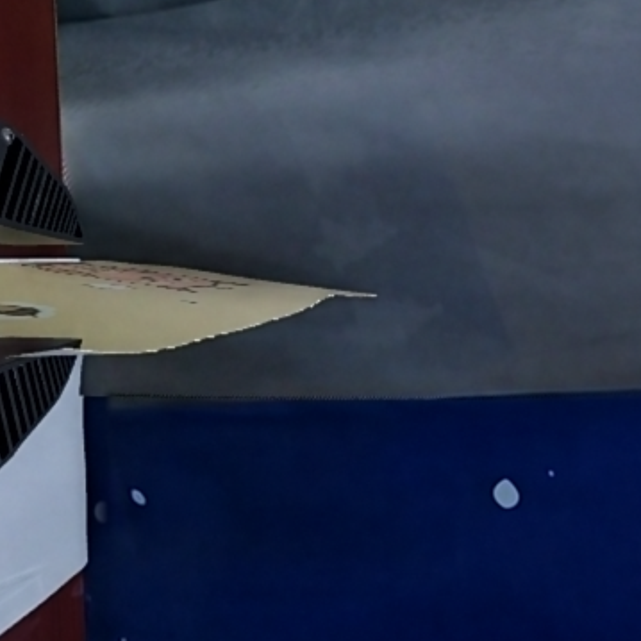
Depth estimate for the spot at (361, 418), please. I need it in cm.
The camera is 45.4 centimetres from the spot at (361, 418).
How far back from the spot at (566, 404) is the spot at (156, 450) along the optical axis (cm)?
That's about 7.8 centimetres.
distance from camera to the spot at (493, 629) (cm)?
Roughly 45.0 centimetres from the viewpoint.
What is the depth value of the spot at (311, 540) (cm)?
The camera is 47.4 centimetres from the spot at (311, 540).
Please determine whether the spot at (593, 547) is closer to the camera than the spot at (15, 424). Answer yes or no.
No
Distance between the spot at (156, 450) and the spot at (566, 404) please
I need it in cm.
Close to 30.0 centimetres.
